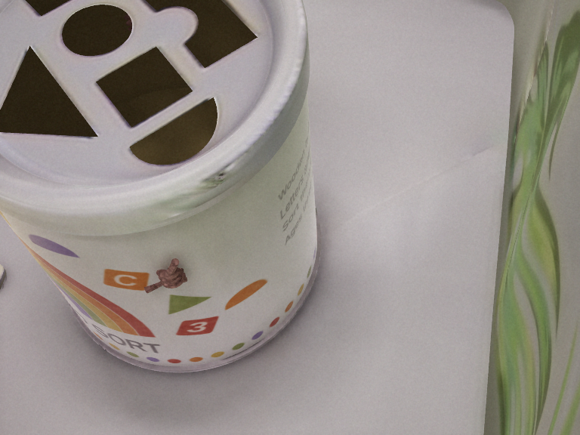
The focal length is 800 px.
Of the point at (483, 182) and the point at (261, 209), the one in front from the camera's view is the point at (261, 209).
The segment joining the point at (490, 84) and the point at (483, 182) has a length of 0.089 m.
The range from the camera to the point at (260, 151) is 0.344 m.
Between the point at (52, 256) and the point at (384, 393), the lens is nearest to the point at (52, 256).
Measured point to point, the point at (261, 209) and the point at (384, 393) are 0.172 m apart.
